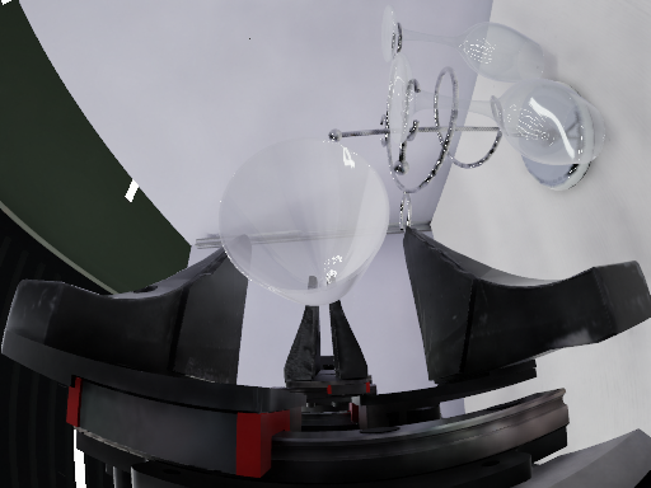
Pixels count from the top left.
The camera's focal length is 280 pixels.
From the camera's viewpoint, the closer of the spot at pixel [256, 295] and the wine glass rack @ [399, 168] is the wine glass rack @ [399, 168].
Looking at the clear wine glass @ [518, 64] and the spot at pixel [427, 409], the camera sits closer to the spot at pixel [427, 409].
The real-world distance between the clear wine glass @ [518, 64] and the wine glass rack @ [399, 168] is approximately 8.3 inches.
